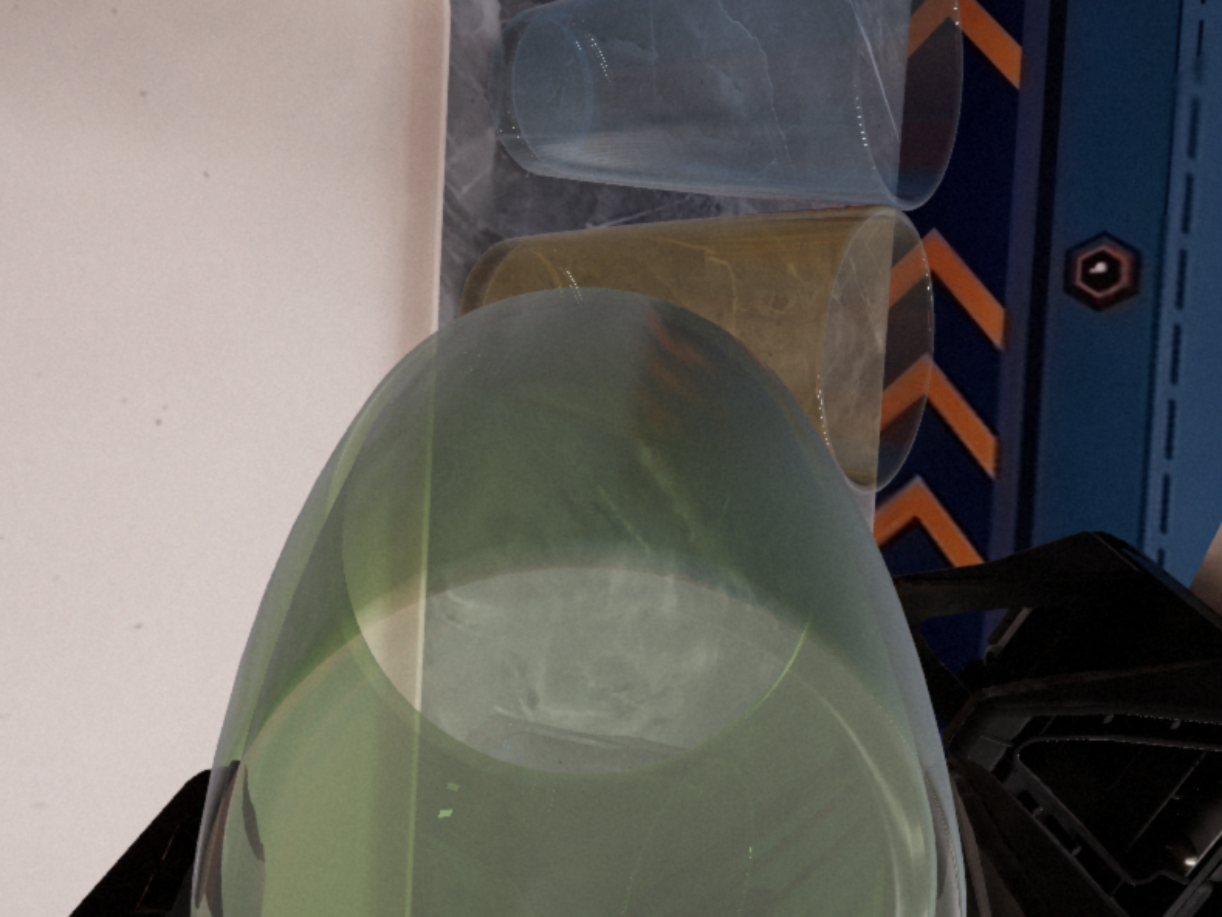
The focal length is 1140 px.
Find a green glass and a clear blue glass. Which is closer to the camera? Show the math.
Green glass: at (508, 629), depth ≈ 7.5 cm
Clear blue glass: at (796, 98), depth ≈ 31.4 cm
Compare the depths: 7.5 < 31.4
Closer to the camera: green glass
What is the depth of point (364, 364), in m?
0.353
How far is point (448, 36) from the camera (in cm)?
35.3
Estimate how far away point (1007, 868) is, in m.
0.078
